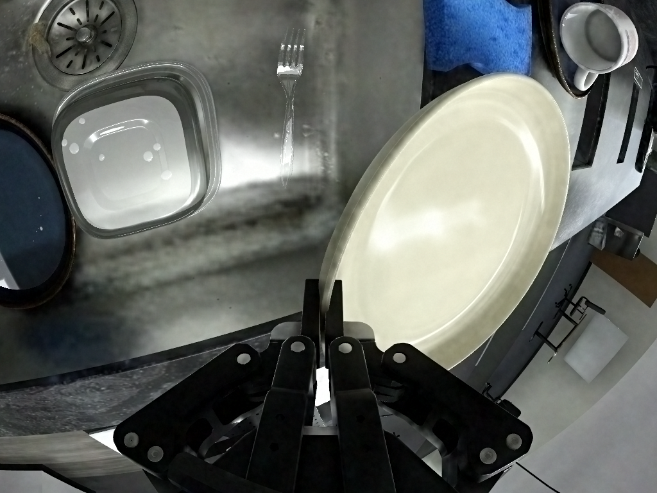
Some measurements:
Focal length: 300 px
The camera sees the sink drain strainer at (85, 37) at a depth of 161 mm.
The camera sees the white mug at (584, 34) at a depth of 205 mm.
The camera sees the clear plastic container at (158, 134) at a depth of 202 mm.
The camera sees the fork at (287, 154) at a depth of 307 mm.
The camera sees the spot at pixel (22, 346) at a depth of 189 mm.
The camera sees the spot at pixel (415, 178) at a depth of 141 mm.
